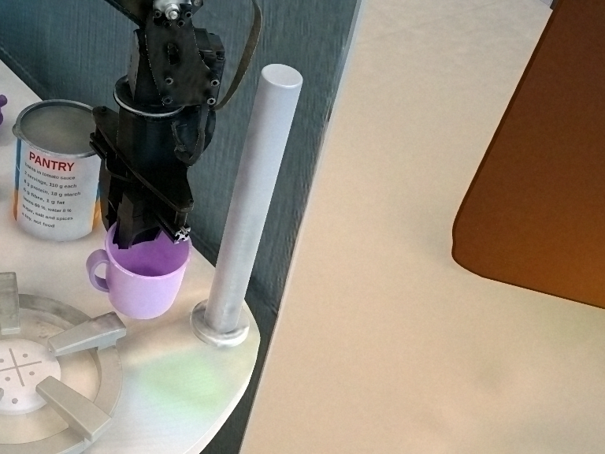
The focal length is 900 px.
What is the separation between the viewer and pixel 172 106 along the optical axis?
0.477 m

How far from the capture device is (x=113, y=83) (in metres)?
0.778

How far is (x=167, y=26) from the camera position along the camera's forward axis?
442 millimetres

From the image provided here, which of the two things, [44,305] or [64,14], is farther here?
[64,14]

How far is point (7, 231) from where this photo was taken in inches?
25.14

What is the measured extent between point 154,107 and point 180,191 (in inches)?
1.98

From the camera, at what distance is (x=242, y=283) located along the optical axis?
0.582 metres

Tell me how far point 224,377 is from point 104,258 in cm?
11.8

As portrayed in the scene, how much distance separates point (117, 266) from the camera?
52.9cm

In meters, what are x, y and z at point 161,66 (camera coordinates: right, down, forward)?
(-0.072, -0.082, 0.459)

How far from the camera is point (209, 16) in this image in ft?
2.126

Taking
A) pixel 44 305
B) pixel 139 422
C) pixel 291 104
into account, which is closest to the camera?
pixel 291 104

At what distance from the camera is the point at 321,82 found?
1.934 feet

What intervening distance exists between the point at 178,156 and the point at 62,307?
0.511 ft

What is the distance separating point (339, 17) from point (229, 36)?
0.370 feet

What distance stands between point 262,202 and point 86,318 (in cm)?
14.6

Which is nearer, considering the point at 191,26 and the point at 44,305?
the point at 191,26

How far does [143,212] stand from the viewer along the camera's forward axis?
525mm

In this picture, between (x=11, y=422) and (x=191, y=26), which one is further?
(x=11, y=422)

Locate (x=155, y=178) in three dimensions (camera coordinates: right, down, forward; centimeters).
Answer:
(-8.3, -2.7, 50.9)

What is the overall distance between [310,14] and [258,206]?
0.431ft

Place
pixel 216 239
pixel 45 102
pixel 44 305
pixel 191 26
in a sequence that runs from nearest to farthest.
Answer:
pixel 191 26, pixel 44 305, pixel 45 102, pixel 216 239

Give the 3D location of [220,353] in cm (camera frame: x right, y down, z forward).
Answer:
(-5.5, 8.5, 60.4)
